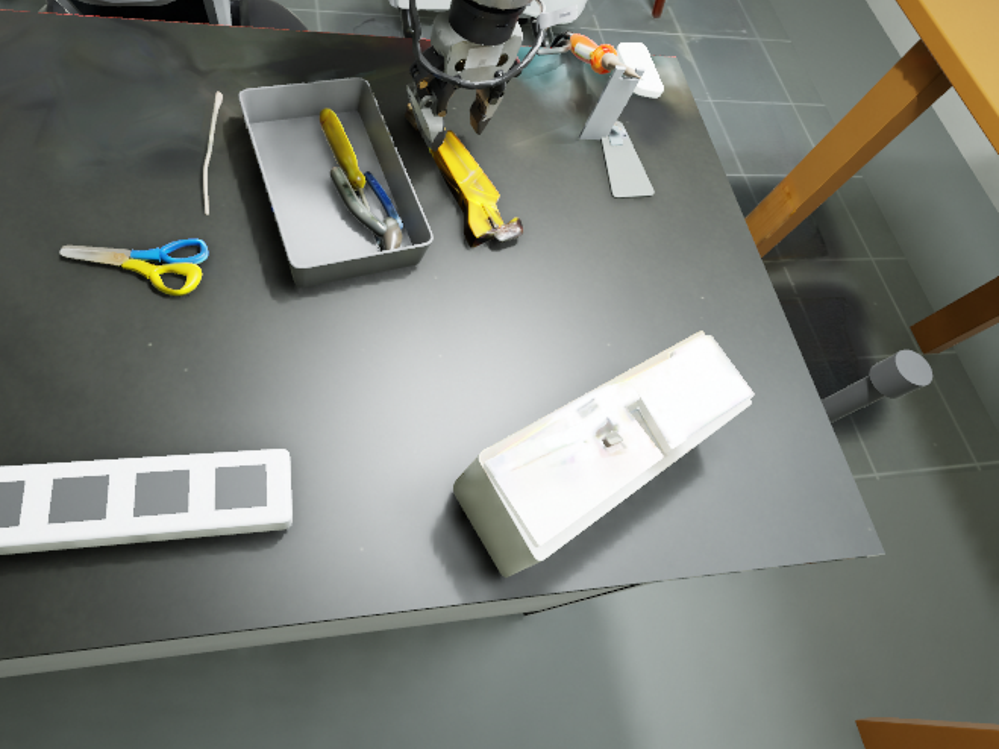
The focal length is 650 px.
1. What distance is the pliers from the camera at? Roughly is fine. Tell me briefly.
Roughly 59 cm from the viewpoint.
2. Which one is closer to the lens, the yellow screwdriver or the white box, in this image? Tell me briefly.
The white box, it seems.
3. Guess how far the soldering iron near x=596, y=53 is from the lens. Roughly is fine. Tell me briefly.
Estimated at 69 cm.
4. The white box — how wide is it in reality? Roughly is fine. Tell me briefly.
8 cm, roughly.
